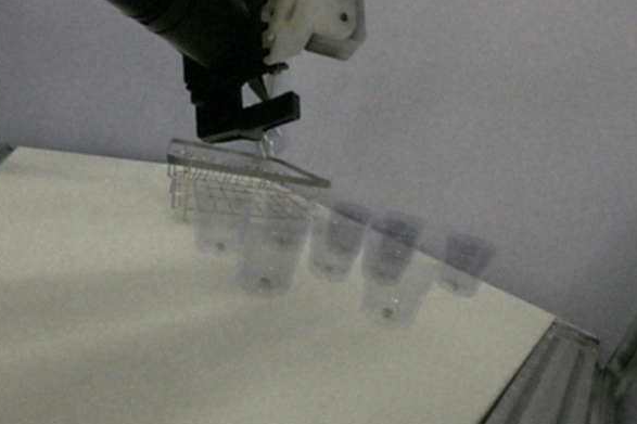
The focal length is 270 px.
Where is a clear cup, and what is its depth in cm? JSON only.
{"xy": [330, 238], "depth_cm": 36.4}
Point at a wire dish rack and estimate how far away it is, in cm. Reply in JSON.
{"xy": [224, 168], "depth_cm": 46.6}
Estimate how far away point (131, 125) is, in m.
0.905
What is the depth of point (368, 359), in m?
0.258
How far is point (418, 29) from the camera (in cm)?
67.8
